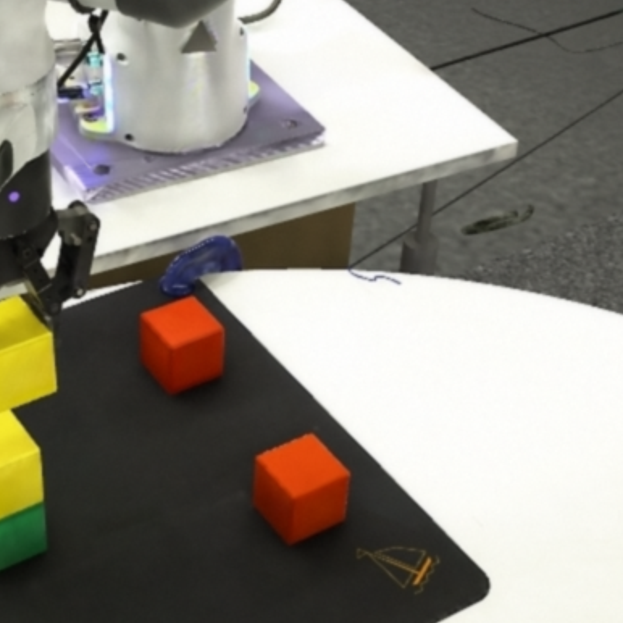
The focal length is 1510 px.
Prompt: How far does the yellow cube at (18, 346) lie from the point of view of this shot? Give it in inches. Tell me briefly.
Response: It's roughly 37 inches from the lens.

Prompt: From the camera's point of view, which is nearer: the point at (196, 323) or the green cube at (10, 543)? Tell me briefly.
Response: The green cube at (10, 543).

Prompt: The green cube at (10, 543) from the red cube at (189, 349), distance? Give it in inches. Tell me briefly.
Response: It comes to 9 inches.

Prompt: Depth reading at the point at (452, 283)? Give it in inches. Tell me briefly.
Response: I'd say 53 inches.

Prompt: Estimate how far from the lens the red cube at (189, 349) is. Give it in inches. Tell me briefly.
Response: Somewhere near 46 inches.

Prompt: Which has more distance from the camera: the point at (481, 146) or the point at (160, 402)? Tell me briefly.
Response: Probably the point at (481, 146).

